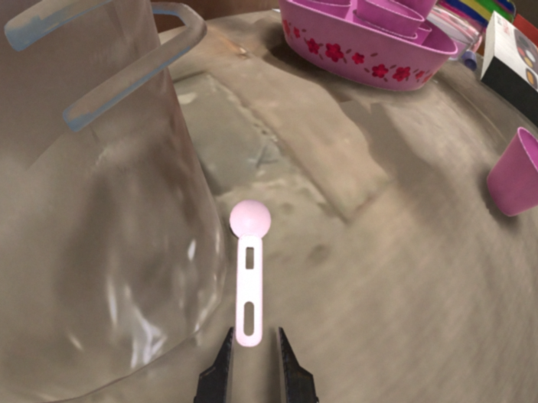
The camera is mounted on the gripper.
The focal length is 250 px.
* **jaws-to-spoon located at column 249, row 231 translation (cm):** left by 0.5, up by 2.8, forward by 5.5
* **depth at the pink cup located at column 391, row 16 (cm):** 15.6
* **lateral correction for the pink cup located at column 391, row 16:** right
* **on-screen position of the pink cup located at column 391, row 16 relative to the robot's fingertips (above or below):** above
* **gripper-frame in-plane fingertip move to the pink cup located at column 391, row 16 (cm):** right by 13.2, up by 21.3
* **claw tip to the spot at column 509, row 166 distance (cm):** 26.1
